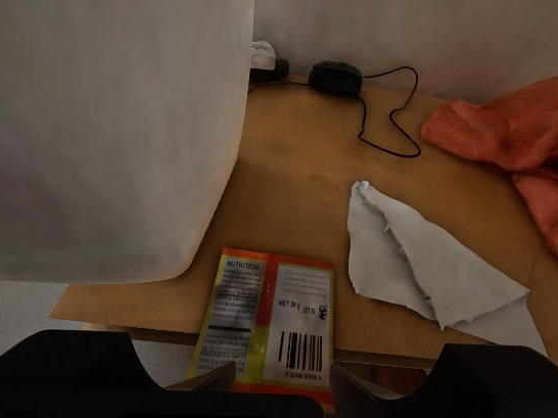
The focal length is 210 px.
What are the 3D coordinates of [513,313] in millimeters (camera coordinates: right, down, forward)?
(259, 113, 225)

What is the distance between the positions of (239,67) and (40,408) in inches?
7.33

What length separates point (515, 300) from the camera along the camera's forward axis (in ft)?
0.759

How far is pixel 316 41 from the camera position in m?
0.414

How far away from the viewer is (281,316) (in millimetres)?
199

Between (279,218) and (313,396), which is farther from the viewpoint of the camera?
(279,218)

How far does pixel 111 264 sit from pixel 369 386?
0.123 metres

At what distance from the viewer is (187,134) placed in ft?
0.361

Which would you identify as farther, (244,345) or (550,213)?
(550,213)

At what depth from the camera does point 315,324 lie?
7.88 inches

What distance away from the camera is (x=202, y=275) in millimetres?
230

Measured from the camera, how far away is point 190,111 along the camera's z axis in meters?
0.105

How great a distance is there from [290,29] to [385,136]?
28.6 cm

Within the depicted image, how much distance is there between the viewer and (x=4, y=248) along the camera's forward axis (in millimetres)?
63

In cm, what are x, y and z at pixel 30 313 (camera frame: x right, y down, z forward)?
(-90.5, 37.6, 86.9)

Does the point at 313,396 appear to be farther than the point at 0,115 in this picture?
Yes

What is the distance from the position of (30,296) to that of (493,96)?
5.352ft
